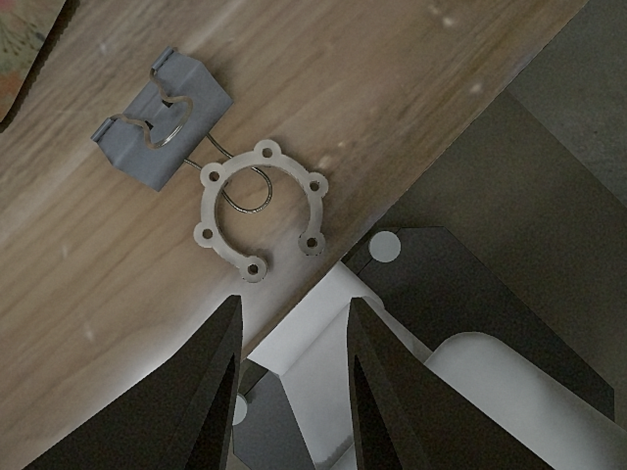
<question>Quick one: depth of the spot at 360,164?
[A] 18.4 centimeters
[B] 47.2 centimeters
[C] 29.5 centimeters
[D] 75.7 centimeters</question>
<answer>[A] 18.4 centimeters</answer>
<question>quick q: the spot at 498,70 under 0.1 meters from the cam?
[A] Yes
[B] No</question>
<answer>[B] No</answer>
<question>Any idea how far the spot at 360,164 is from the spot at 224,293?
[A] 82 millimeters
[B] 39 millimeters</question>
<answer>[A] 82 millimeters</answer>
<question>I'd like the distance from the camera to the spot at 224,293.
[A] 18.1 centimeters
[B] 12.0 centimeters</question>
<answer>[A] 18.1 centimeters</answer>
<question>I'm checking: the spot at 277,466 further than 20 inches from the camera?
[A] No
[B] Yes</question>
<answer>[B] Yes</answer>
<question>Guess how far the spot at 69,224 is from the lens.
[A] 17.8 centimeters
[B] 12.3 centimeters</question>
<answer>[A] 17.8 centimeters</answer>
